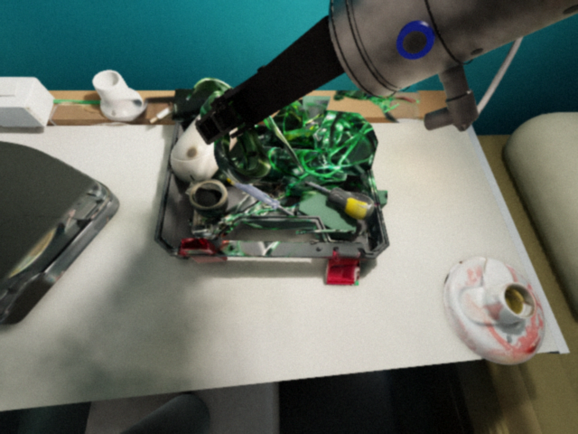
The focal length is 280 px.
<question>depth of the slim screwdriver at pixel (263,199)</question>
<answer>39.0 centimeters.</answer>
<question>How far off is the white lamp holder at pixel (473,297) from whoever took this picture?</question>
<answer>36.5 centimeters.</answer>
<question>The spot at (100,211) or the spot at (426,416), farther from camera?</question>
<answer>The spot at (426,416).</answer>
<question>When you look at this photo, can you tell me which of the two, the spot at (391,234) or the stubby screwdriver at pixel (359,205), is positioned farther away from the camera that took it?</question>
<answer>The spot at (391,234).</answer>
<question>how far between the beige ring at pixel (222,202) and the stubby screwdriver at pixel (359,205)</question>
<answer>17.9 centimeters.</answer>
